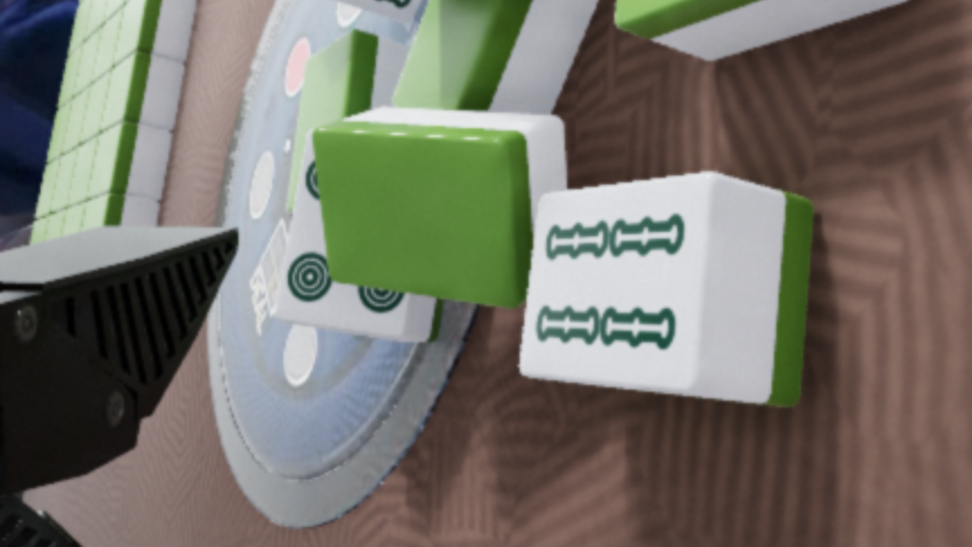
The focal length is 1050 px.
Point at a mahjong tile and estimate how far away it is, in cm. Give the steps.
Location: (464, 199)
Opposite edges: (433, 297), (442, 110)
Span in pixels = sqrt((442 - 433)**2 + (297 - 110)**2) = 187 px
Real span ~ 4.1 cm
Distance = focal length * real span / span in pixels = 1050 * 4.1 / 187 = 23.0 cm
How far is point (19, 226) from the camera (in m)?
1.381
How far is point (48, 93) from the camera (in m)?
1.337
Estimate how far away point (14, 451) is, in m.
0.131
